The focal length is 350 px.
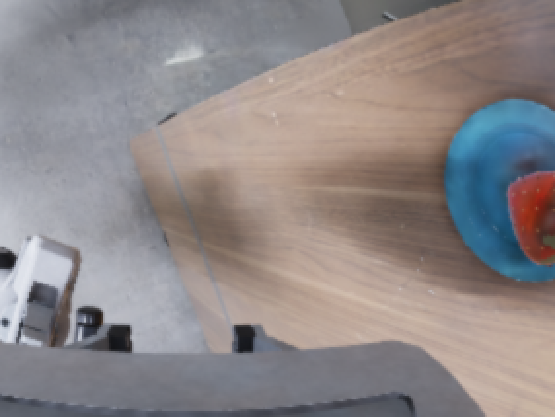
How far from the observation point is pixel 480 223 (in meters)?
0.193

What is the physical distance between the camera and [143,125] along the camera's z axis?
0.758 m

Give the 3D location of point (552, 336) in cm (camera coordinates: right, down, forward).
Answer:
(18.3, 7.3, 17.0)

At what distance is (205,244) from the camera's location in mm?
598

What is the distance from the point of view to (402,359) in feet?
0.396

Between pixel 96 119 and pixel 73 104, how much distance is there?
0.066 metres

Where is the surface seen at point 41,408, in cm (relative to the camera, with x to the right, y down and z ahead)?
(-6.4, 5.8, 7.2)

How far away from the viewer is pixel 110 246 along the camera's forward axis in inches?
28.83

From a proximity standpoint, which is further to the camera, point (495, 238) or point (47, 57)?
point (47, 57)

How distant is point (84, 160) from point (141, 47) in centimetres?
30.7

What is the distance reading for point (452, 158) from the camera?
0.189 meters

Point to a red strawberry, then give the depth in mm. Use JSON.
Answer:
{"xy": [554, 221], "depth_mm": 125}

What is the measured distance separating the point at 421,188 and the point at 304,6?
101.4 cm

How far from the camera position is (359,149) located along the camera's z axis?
258 mm

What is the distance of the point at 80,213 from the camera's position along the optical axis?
0.688 meters

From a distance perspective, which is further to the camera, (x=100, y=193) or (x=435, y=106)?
(x=100, y=193)

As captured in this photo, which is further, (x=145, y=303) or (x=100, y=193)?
(x=145, y=303)

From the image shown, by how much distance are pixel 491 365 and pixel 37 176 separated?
811 mm
